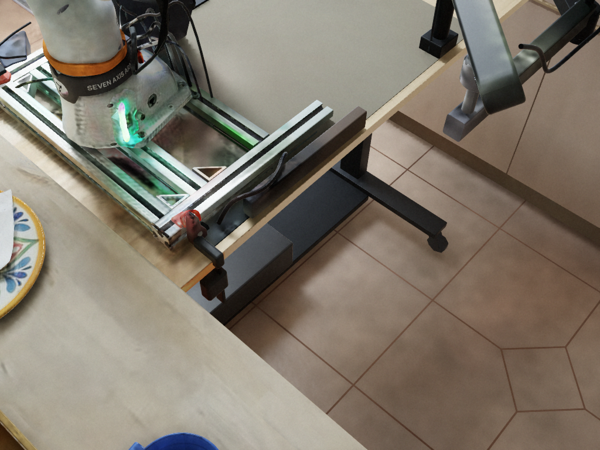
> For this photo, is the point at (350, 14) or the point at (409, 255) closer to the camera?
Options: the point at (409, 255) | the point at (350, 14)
the point at (350, 14)
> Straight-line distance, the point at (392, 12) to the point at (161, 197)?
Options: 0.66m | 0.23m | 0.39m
0.66m
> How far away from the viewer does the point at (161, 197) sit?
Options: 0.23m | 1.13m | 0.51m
1.13m
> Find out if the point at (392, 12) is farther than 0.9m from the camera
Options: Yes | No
Yes
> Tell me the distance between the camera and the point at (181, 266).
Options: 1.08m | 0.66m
1.08m
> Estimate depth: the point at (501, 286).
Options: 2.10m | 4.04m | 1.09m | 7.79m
2.10m
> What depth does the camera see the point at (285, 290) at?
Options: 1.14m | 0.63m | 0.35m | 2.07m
2.07m
